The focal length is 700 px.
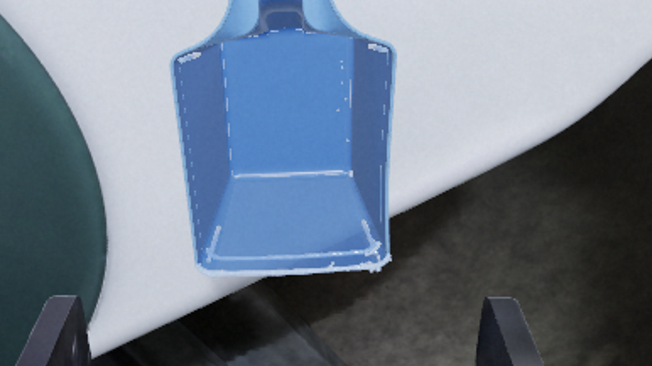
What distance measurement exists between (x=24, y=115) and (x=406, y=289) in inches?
51.63

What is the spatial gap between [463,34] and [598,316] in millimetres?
1463

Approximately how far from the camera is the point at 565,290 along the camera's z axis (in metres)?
1.509

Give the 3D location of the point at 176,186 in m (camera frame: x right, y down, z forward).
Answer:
(-0.055, 0.001, 0.257)

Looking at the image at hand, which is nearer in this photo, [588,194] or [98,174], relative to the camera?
[98,174]

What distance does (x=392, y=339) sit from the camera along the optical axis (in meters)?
1.562

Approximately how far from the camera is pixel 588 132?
1321 millimetres

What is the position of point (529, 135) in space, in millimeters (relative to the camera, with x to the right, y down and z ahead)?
(74, -17, 257)

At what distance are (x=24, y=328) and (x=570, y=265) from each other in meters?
1.359

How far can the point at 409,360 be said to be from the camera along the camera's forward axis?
5.230ft

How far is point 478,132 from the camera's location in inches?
10.00

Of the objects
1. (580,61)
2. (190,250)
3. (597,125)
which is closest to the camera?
(580,61)

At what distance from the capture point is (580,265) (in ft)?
4.845

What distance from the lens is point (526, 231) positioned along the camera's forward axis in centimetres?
142.9

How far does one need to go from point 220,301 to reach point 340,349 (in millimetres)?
325

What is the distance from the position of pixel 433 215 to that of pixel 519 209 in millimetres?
170

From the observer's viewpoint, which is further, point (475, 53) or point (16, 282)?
point (16, 282)

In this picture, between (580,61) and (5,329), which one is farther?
(5,329)

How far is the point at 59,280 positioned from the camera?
0.266 m

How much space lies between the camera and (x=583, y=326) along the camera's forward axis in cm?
156.2

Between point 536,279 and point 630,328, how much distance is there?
0.883ft

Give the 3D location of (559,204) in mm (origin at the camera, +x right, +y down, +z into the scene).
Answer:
(459, 43, 1399)

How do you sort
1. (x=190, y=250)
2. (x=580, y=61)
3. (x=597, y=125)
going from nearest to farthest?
(x=580, y=61) → (x=190, y=250) → (x=597, y=125)
